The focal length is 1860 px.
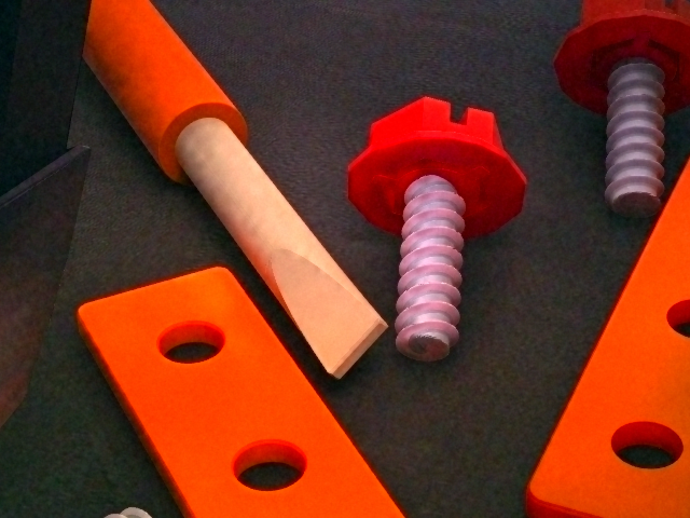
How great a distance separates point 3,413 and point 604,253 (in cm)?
17.3

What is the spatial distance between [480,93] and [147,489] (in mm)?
141

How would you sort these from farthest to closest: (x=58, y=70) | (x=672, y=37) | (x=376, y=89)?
(x=376, y=89)
(x=672, y=37)
(x=58, y=70)

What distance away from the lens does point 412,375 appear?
1.091 feet

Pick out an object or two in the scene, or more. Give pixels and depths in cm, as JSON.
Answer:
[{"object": "orange strip", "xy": [208, 453], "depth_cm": 30.8}, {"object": "red headed toy bolt", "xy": [628, 79], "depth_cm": 37.9}]

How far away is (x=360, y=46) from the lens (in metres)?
0.429

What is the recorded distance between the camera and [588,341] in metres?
0.339

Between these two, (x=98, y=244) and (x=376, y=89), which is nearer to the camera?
(x=98, y=244)

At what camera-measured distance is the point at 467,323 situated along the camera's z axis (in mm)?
344

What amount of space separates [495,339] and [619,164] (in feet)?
0.165

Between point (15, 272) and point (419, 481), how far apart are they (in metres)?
0.122

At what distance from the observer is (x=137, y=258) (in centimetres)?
36.3

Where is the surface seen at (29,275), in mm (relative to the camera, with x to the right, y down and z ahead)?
(-35, 2, 206)

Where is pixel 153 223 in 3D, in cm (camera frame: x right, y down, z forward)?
(-3.8, -0.7, 37.3)

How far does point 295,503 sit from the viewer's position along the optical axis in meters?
0.298

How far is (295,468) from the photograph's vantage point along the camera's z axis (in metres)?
0.313

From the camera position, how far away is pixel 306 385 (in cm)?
32.1

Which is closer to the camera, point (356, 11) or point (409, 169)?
point (409, 169)
